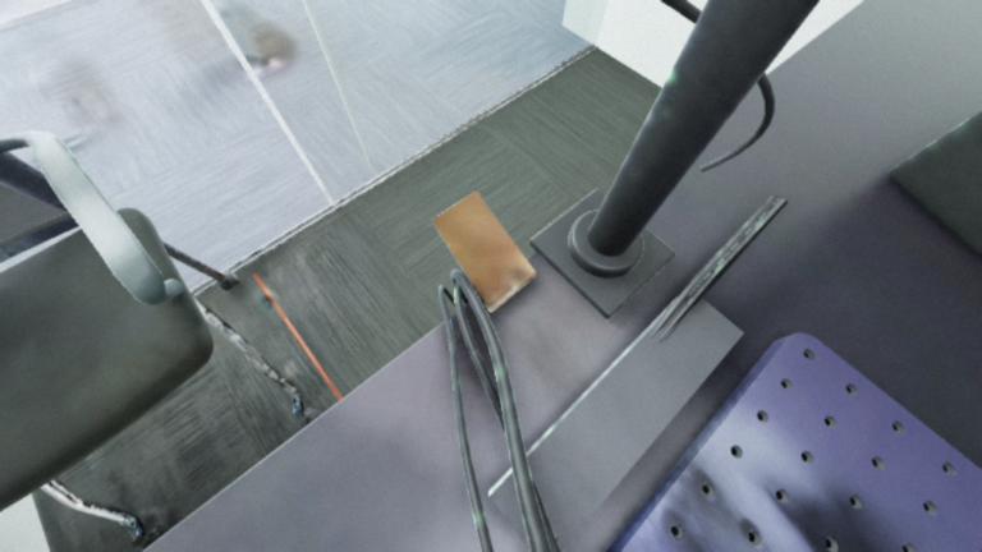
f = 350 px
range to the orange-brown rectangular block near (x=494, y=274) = 22.1 cm.
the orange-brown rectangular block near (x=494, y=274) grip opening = 4.0 cm.
